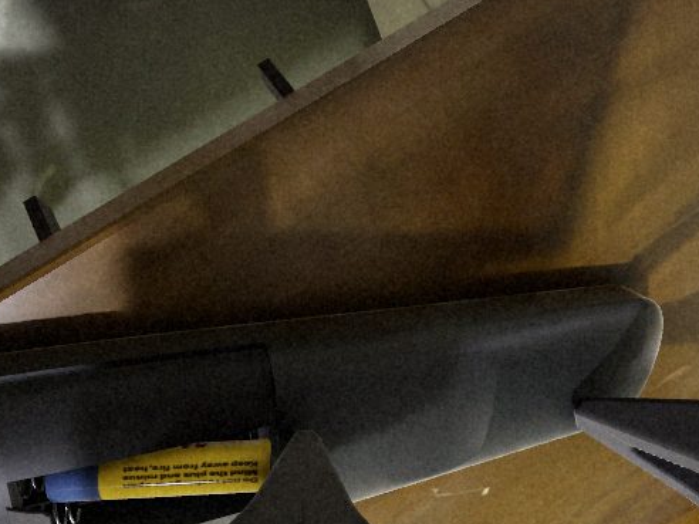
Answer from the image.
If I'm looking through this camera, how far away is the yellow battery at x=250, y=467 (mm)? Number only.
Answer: 107
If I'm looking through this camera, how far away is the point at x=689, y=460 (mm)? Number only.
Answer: 128
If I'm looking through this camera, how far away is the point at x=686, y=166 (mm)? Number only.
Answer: 165
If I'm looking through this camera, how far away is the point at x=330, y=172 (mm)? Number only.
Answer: 124
